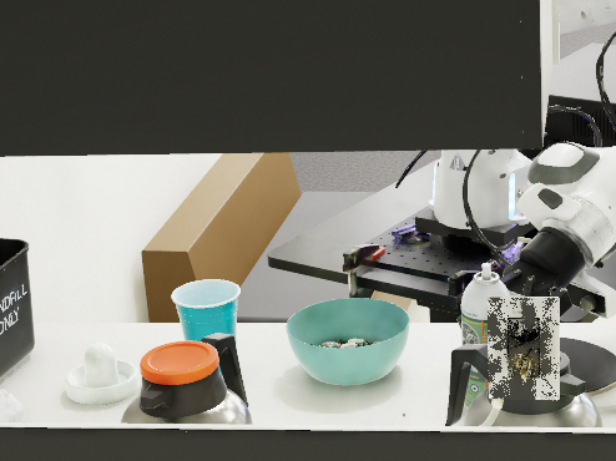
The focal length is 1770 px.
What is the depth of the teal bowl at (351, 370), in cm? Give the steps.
True size ≈ 16.0 cm
Edge pixels: (289, 341), (407, 341)
Apparent size = 407 - 289 = 118 px
Depth = focal length × true size / apparent size = 1770 × 16.0 / 118 = 240.0 cm
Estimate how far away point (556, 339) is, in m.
1.87
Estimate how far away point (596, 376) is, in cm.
235.0
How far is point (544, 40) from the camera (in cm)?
181.9
